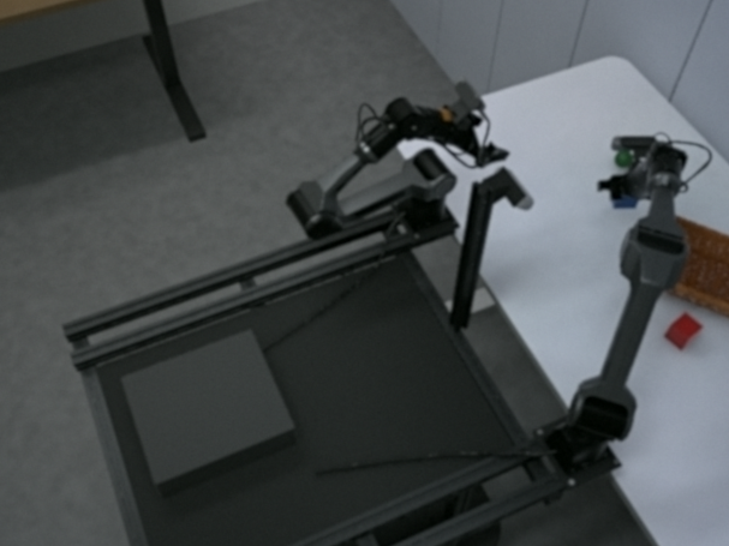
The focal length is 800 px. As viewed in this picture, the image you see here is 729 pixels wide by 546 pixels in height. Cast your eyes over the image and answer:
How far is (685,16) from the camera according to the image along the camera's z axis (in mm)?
1921

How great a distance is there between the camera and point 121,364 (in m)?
1.564

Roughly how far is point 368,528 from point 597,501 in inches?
42.99

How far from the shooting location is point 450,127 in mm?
1509

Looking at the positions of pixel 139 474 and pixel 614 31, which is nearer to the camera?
pixel 139 474

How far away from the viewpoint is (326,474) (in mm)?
1431

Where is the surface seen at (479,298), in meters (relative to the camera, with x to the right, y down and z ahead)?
(0.371, 0.081, 2.576)

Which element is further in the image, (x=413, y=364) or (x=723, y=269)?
(x=723, y=269)

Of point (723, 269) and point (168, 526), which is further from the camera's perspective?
point (723, 269)

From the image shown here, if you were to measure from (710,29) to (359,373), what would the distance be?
1145 millimetres

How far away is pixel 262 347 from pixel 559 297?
0.637m

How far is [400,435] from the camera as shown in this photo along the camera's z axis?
4.849 ft

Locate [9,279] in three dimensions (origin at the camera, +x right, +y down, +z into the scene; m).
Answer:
(-1.187, 0.020, 2.651)

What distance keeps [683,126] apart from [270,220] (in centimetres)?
138.7

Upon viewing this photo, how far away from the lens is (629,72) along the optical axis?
2131mm

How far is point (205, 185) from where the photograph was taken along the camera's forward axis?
2.900 metres

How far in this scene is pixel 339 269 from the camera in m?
1.678
